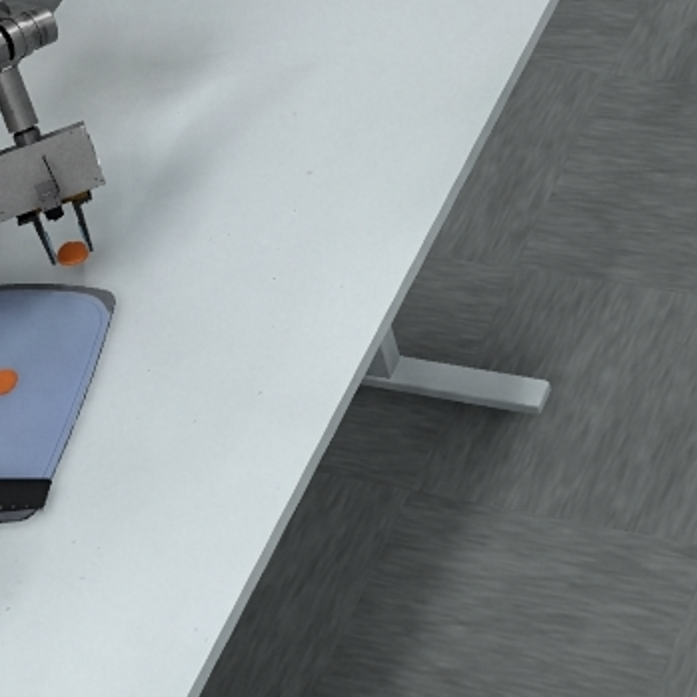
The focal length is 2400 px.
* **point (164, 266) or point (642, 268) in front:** point (164, 266)
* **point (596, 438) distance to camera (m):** 3.86
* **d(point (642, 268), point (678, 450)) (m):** 0.41
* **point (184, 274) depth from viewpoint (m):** 3.19
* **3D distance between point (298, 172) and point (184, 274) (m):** 0.22
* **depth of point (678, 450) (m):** 3.81
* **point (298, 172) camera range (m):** 3.27
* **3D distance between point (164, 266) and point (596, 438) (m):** 0.96
